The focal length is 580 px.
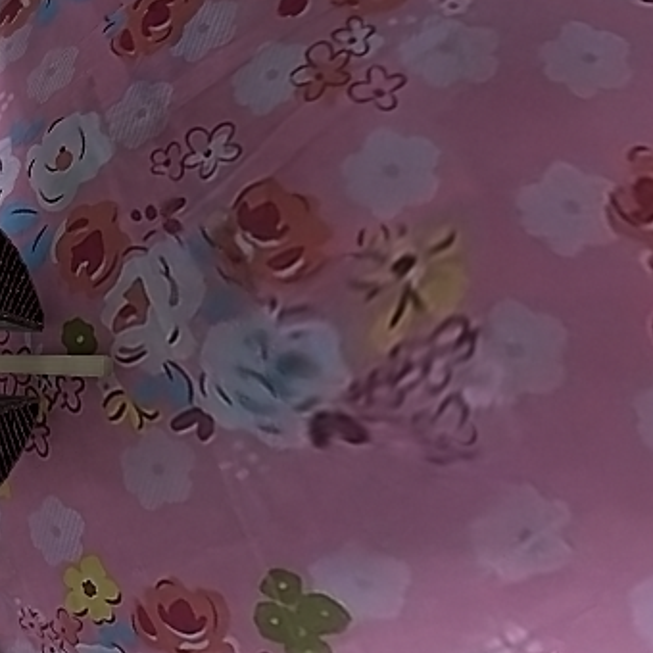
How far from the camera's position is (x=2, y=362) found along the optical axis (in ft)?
0.597

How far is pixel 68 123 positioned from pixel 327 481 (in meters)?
0.157

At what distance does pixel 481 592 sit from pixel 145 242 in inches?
5.68

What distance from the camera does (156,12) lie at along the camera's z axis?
18.6 centimetres

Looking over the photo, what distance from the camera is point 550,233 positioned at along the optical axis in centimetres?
14.4

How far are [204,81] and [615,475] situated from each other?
0.168 metres

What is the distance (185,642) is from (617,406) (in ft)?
0.474

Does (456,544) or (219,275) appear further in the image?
(219,275)

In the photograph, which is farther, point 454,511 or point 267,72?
point 267,72

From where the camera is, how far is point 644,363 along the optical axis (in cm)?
13.4

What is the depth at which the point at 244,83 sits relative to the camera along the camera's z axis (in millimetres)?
173

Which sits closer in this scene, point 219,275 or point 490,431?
point 490,431

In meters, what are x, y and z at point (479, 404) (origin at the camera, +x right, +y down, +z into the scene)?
(0.040, 0.019, 0.145)

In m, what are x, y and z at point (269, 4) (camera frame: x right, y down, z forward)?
(-0.014, -0.108, 0.173)

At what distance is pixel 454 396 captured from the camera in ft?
0.482

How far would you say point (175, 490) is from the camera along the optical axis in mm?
165

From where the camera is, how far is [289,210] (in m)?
0.164
